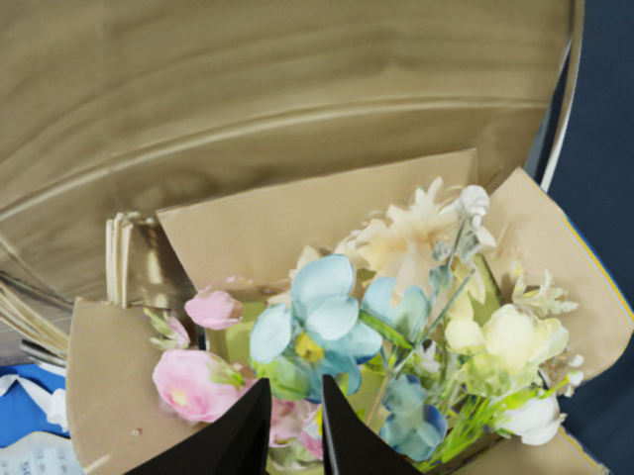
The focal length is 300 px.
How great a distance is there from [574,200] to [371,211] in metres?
0.18

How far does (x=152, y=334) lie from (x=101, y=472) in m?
0.09

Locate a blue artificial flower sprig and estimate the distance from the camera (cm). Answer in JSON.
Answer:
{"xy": [380, 292], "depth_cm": 15.0}

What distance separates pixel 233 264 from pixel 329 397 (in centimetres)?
12.3

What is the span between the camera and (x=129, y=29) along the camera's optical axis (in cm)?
8.0

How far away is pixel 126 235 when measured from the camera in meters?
0.14

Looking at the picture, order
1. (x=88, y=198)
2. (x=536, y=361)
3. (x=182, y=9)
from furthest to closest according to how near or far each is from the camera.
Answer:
(x=88, y=198), (x=536, y=361), (x=182, y=9)

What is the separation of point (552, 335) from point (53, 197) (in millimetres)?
267

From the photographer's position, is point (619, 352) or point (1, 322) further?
point (1, 322)

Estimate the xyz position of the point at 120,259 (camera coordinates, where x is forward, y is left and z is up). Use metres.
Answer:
(0.145, 0.111, -0.013)

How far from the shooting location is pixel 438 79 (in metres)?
0.14

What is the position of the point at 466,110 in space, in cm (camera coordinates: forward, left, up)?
(16.5, -9.5, 8.1)

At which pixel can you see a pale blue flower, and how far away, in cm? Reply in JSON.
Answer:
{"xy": [322, 329], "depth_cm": 12.6}

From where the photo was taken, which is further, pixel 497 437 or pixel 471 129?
pixel 471 129

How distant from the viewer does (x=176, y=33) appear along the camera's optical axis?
9.0 centimetres

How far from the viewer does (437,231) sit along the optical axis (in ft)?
0.52

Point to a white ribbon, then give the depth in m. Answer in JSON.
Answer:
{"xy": [33, 388], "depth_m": 0.210}

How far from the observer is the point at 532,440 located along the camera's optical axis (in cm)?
11.6

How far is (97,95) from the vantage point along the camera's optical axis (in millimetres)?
95

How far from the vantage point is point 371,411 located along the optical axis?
4.87 inches
